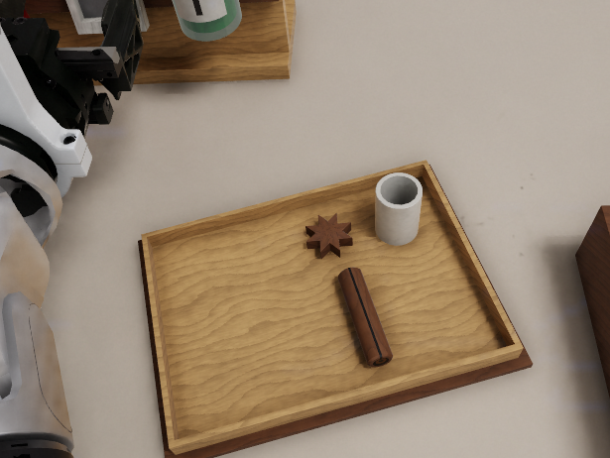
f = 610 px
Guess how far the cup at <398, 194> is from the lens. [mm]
332
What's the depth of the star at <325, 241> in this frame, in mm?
331
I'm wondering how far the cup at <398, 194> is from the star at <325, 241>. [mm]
47
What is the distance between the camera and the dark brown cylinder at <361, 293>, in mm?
305
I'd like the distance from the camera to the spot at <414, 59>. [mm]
429
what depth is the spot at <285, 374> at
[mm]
297
